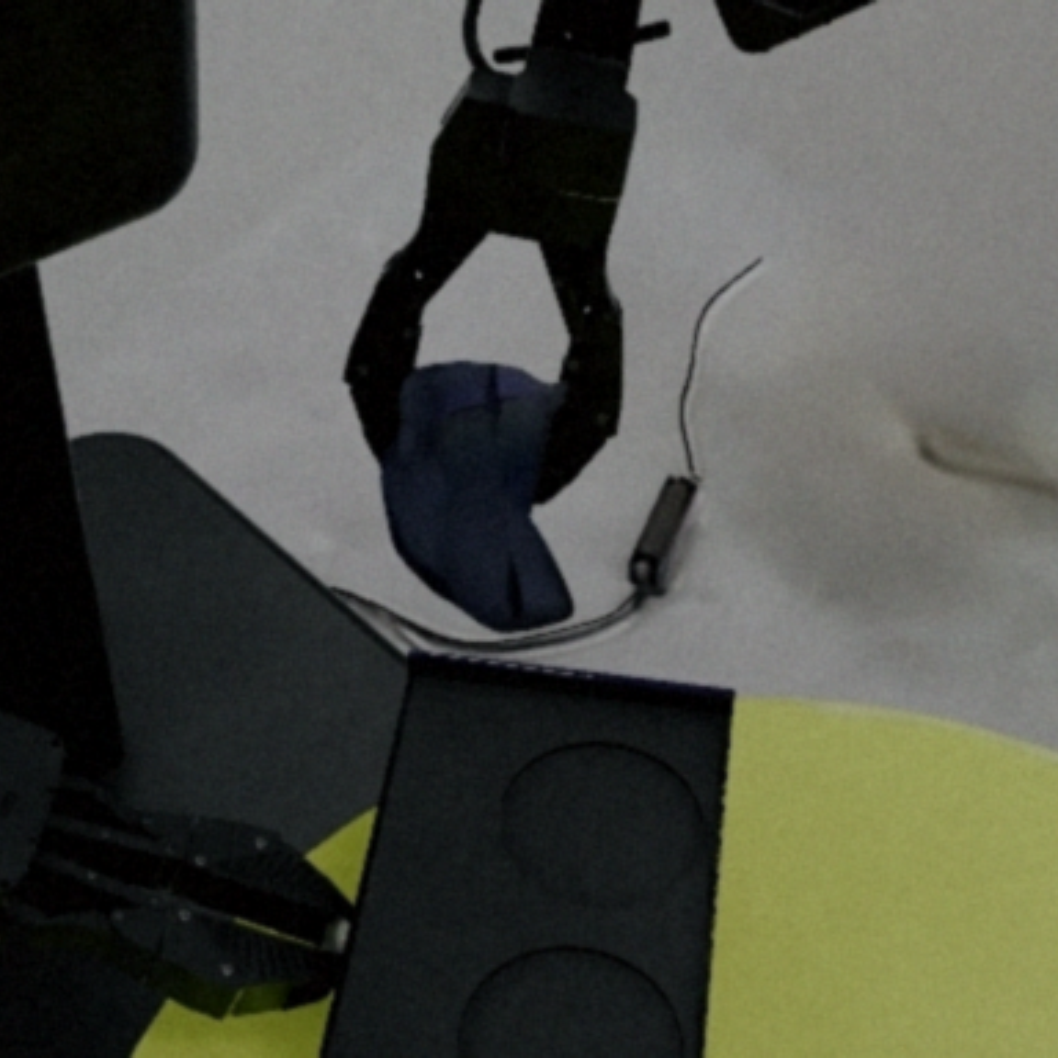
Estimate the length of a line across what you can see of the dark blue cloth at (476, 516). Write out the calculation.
Actual size ≈ 11.7 cm
Edges: (471, 361), (480, 624)
Apparent size = √((480 − 471)² + (624 − 361)²) = 263 px
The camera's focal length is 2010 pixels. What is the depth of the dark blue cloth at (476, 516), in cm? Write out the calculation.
Depth = focal length × actual size ÷ apparent size = 2010 × 11.7 ÷ 263 = 89.4 cm
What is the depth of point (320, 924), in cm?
82.1
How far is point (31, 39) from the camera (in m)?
0.79
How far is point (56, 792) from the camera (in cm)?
81.2
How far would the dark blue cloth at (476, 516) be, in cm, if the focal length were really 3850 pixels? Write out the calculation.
Depth = focal length × actual size ÷ apparent size = 3850 × 11.7 ÷ 263 = 171.3 cm
